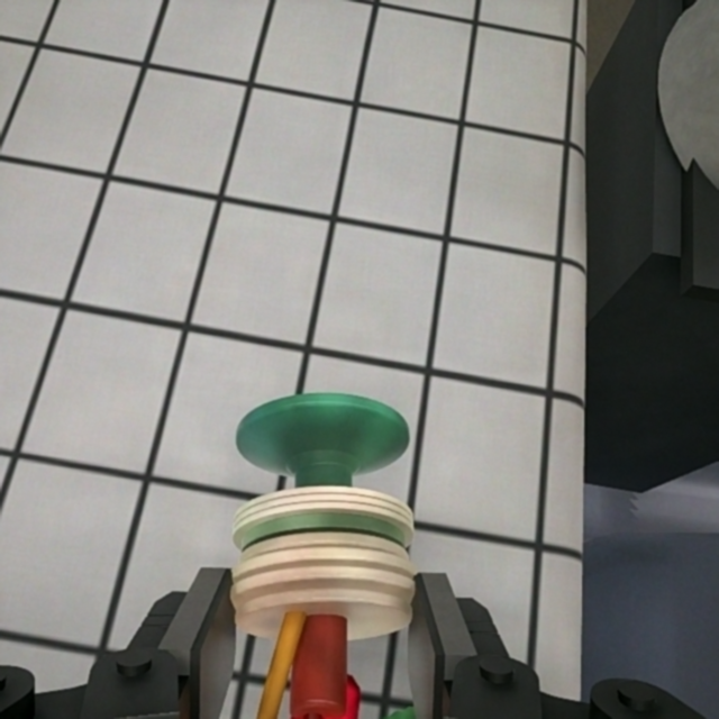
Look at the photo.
### checking depth order, the spot at pixel (82,348) or the spot at pixel (657,406) nearer the camera?
a: the spot at pixel (657,406) b: the spot at pixel (82,348)
b

### Where along the depth axis is the spot at pixel (145,197), counting from the camera?
a: 0.372 m b: 0.246 m
b

### Can you tell if the spot at pixel (589,412) is more than 0.3 m away from the camera?
a: No b: Yes
b

### Say which is nearer to the lens: the spot at pixel (258,20) or the spot at pixel (660,372).
a: the spot at pixel (660,372) b: the spot at pixel (258,20)
b

### Checking: how far is the spot at pixel (520,574) from my camera right now?
a: 1.026 m b: 0.359 m c: 0.213 m d: 0.607 m
c

### what's the real distance the spot at pixel (657,406) to the spot at pixel (82,348)
a: 1.388 m b: 0.293 m c: 0.135 m d: 0.638 m
b

